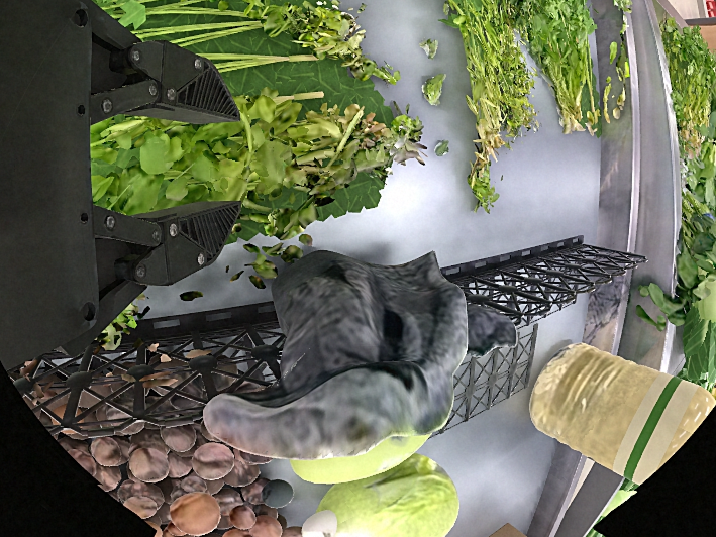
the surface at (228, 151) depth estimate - 202 mm
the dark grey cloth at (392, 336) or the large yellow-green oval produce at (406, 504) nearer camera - The dark grey cloth
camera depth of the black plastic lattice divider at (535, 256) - 473 mm
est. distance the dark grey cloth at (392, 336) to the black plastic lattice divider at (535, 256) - 326 mm
